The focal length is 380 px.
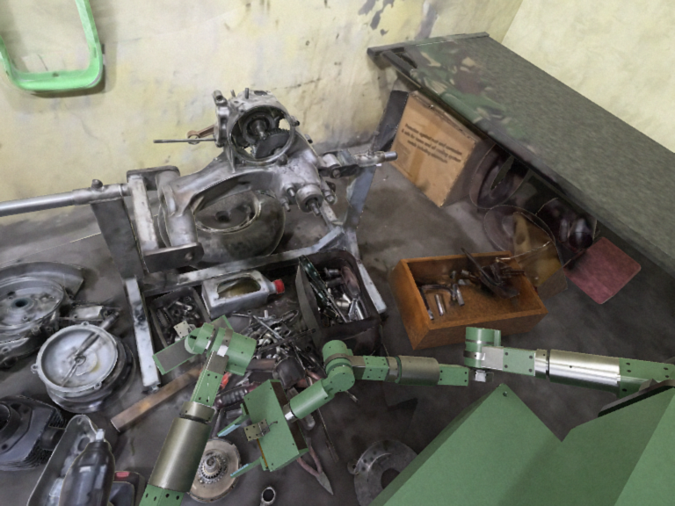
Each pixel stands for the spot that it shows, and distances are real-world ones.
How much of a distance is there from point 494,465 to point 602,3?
174.4cm

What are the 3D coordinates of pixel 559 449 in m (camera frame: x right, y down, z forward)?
(0.343, 0.303, 0.588)

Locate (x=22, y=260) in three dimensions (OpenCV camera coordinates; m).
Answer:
(-0.904, 0.021, 1.094)

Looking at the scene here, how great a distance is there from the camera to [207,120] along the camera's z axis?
1.197 meters

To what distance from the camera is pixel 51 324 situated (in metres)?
0.939

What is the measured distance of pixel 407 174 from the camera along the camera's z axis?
5.458 ft

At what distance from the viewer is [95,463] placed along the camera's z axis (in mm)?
621

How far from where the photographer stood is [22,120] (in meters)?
0.896

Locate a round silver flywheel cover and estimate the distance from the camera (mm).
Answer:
(62, 356), 851 mm

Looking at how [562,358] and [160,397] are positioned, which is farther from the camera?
[160,397]

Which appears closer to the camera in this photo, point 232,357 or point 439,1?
point 232,357

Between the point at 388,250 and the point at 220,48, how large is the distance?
831 millimetres

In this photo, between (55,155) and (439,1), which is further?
(439,1)

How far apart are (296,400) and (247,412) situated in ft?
0.400

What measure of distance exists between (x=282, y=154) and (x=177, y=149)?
50.1 centimetres

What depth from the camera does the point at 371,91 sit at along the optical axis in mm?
1556

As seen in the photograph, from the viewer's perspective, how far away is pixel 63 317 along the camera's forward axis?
94.9 centimetres

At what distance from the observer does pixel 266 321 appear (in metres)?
1.094
